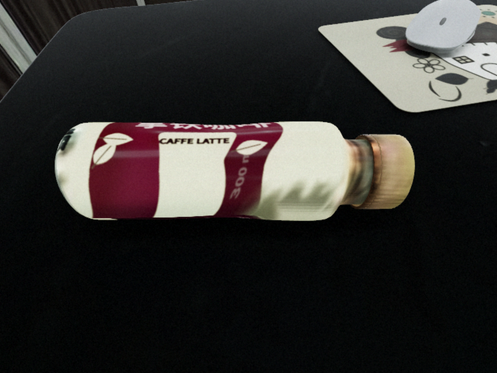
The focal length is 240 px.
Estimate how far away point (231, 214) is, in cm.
12.7
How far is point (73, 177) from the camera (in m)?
0.11
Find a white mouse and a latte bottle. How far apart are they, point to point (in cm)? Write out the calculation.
White mouse: at (433, 35), depth: about 24.8 cm
Latte bottle: at (120, 180), depth: about 11.3 cm
Gap in the image plane: about 30.5 cm
Depth gap = 24.8 - 11.3 = 13.5 cm
Distance = sqrt(gap in the image plane^2 + depth gap^2) = sqrt(30.5^2 + 13.5^2) = 33.4 cm
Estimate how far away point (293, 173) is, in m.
0.11
